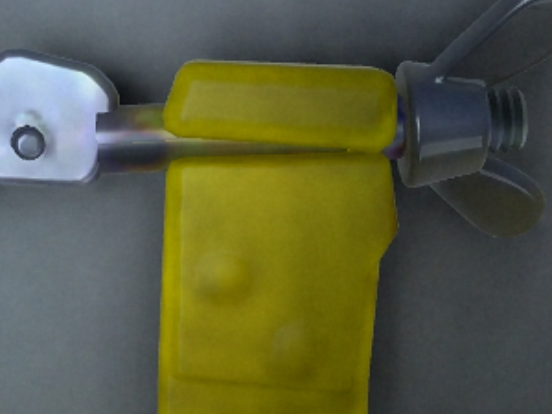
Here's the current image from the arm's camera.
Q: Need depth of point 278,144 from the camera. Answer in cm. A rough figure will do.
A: I'd estimate 10 centimetres.
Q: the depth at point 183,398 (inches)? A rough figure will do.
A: 4 inches.
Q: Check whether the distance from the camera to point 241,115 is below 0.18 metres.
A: Yes.
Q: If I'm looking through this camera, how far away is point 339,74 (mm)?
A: Somewhere near 100 millimetres.
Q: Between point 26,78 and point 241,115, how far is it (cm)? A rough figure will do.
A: The distance is about 2 centimetres.
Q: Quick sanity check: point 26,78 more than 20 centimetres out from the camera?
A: No.
